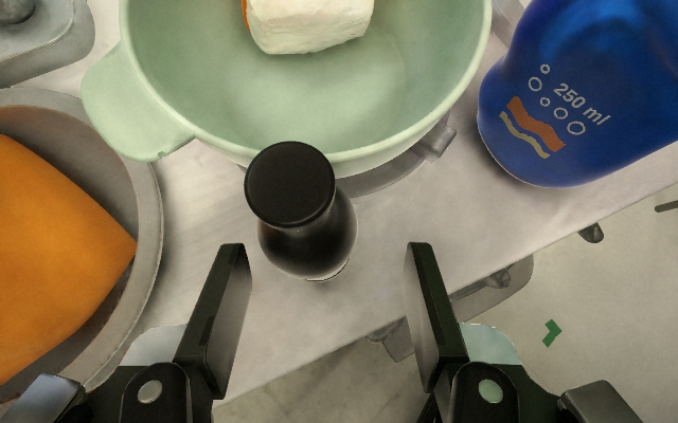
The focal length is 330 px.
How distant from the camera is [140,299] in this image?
0.497 ft

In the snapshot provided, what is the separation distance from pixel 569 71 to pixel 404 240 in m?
0.10

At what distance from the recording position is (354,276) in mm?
164

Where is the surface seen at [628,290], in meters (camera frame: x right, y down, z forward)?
(0.912, 0.249, 1.044)

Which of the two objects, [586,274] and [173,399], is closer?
[173,399]

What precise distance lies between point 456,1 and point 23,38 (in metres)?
0.22

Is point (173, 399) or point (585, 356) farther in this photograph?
point (585, 356)

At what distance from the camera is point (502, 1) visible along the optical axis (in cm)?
18.8

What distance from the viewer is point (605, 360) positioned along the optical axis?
0.99 metres

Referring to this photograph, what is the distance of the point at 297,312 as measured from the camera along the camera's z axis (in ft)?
0.52

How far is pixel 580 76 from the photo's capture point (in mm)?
113

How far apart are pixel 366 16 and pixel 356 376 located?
99.9cm

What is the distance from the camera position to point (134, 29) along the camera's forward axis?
0.11 metres

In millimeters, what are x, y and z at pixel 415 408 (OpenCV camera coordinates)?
(219, 564, 946)

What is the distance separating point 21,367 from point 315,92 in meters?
0.17

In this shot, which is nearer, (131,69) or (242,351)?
(131,69)

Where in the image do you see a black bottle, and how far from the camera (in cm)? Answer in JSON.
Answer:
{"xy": [298, 220], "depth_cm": 5.8}

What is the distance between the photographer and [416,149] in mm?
162
